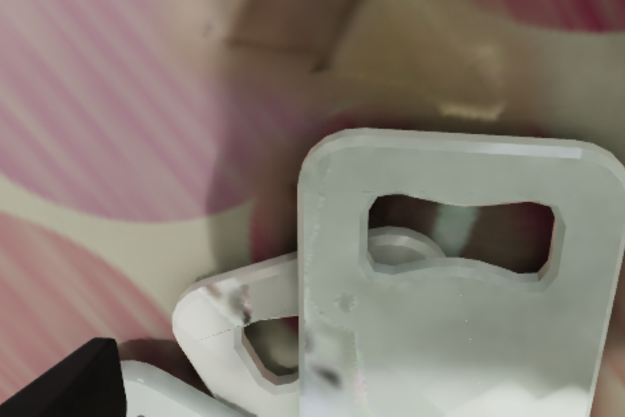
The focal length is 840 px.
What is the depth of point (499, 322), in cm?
13.1
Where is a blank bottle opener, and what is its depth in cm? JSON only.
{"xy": [384, 326], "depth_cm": 13.3}
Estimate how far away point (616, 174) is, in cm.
11.8
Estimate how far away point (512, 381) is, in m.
0.137
